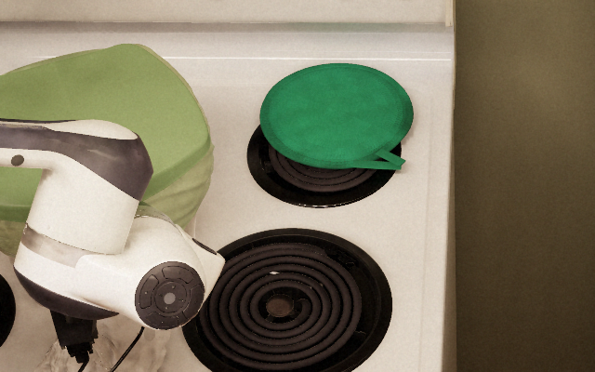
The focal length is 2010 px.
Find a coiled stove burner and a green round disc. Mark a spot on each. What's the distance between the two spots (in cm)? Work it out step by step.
Coiled stove burner: pixel (352, 178), depth ≈ 247.4 cm
Green round disc: pixel (305, 124), depth ≈ 252.7 cm
Difference in the image plane ≈ 8.9 cm
Depth difference = 252.7 − 247.4 = 5.3 cm
Total distance = √(difference in the image plane² + depth difference²) = √(8.9² + 5.3²) = 10.4 cm
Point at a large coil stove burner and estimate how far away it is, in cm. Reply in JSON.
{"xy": [275, 308], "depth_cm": 234.0}
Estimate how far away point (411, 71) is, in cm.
260.6
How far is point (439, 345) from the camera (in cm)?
229.1
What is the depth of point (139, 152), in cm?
189.2
